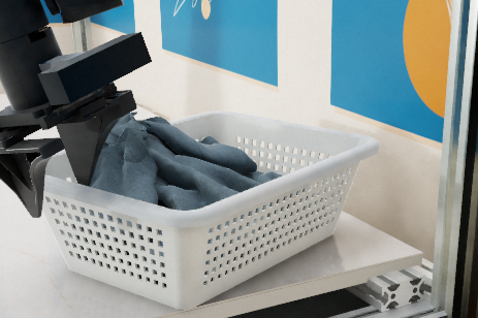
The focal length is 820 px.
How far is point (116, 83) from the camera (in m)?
1.712
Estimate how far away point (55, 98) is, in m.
0.620
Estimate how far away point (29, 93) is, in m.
0.676
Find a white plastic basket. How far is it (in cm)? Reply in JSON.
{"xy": [180, 264], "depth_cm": 73.1}
